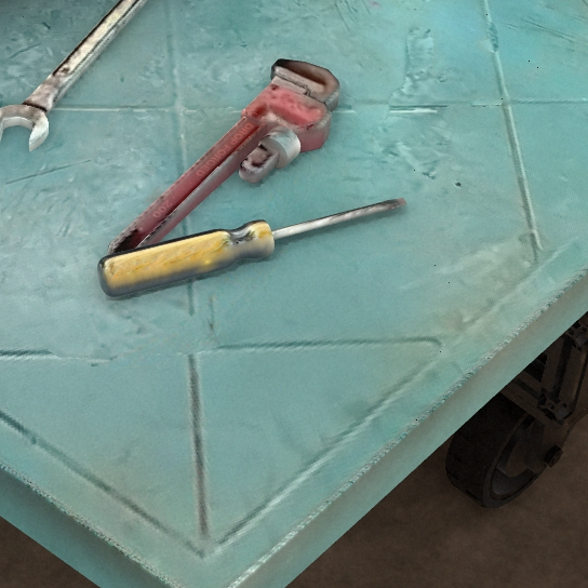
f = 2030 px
Please tell me the depth of the yellow black screwdriver at (205, 253) as seen from the camera. Report lengths in inches. Round it. 40 inches.
Please tell me the depth of the red pipe wrench at (268, 124) as seen from the camera. Report lengths in inches. Round it. 43 inches.
Please tell me the depth of pixel (448, 5) as seen from the camera. Report lengths in inches. Round it. 47 inches.
Please tell me the depth of pixel (42, 386) as seen from the camera. Report lengths in inches. Round it. 38 inches.
Please tell me the depth of pixel (50, 48) as seen from the camera. Report lengths in inches. Round it. 45 inches.
Please tell me the depth of pixel (417, 437) as seen from the camera. Report lengths in inches. Round it. 39 inches.
How far from the camera would you say pixel (305, 97) is (inches)? Round it. 44 inches.
